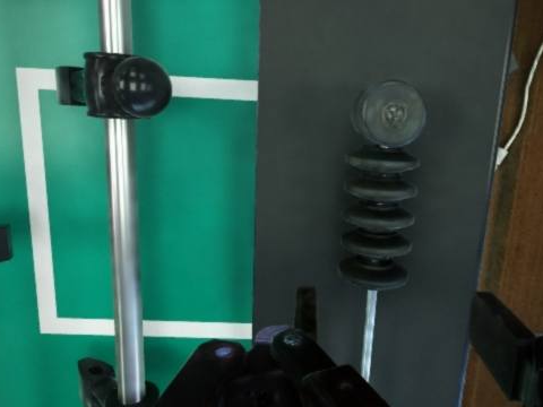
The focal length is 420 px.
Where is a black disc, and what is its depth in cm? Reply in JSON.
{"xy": [372, 279], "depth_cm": 17.9}
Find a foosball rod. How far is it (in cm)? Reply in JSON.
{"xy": [140, 86], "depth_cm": 20.3}
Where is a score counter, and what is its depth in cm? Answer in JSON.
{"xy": [376, 112], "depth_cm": 16.4}
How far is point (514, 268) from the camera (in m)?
1.15
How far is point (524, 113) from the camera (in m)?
1.05
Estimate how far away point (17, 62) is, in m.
0.29
